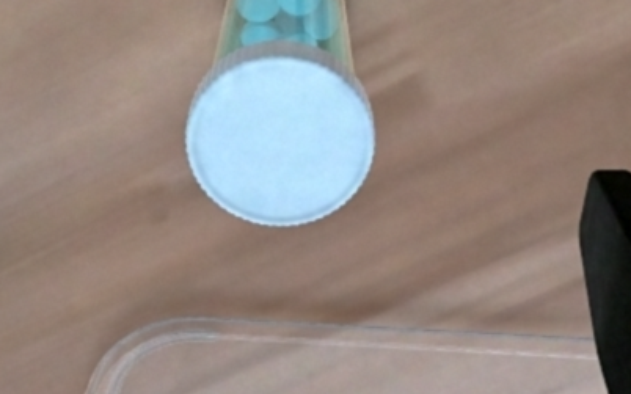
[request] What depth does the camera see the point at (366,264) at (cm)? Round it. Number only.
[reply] 23
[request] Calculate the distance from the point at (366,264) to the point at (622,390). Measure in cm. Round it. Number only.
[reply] 12
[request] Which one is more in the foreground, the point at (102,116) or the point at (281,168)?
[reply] point at (281,168)
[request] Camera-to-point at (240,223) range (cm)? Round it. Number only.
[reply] 22
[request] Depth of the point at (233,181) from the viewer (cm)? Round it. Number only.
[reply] 15
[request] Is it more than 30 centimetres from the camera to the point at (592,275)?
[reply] no
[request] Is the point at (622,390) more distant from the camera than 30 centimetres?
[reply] no
